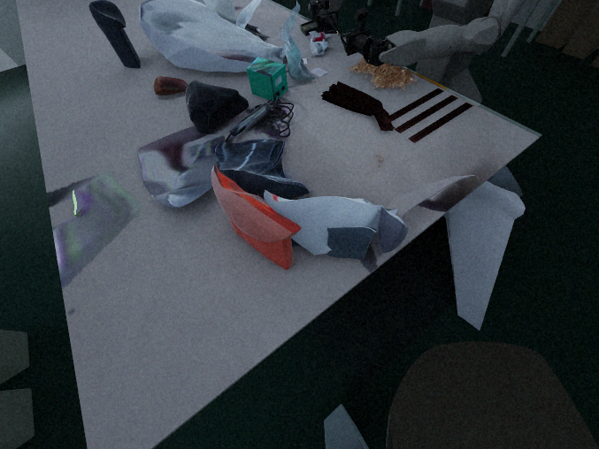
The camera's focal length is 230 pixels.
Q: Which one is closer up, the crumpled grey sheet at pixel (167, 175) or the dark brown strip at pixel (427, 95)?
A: crumpled grey sheet
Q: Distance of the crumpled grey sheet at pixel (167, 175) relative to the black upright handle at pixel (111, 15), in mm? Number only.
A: 889
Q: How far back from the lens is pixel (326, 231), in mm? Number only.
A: 541
